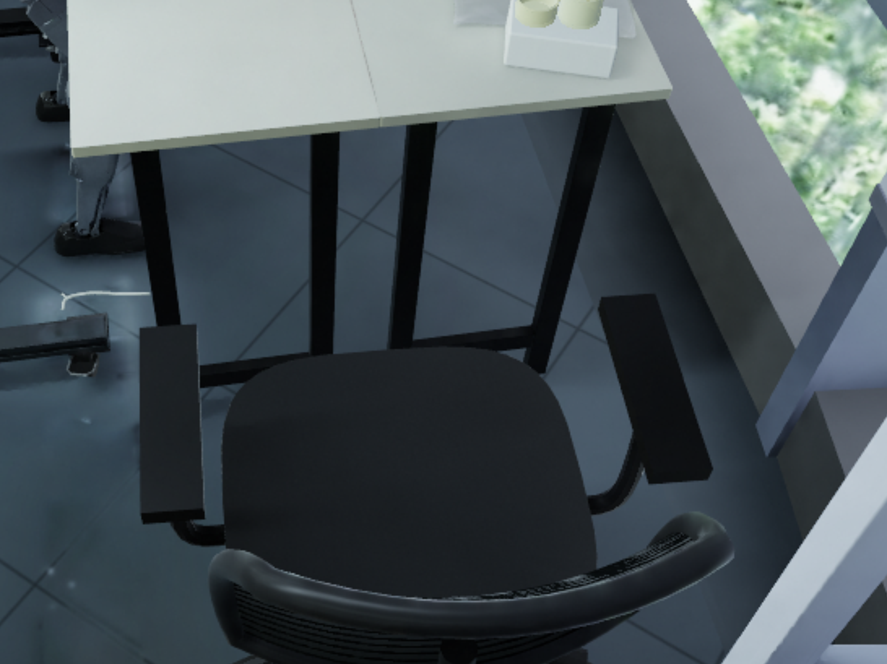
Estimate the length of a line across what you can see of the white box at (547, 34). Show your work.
Physical size ≈ 15.1 cm
Edges: (505, 30), (617, 43)
Apparent size = √((617 - 505)² + (43 - 30)²) = 113 px
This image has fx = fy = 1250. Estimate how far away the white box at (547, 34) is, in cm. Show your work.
Distance = focal length · physical size / apparent size = 1250 · 15.1 / 113 = 167.0 cm
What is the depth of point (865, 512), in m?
0.580
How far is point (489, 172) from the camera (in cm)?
268.1
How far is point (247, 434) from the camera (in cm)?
169.7
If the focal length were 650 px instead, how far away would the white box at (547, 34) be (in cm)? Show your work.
Distance = focal length · physical size / apparent size = 650 · 15.1 / 113 = 86.9 cm
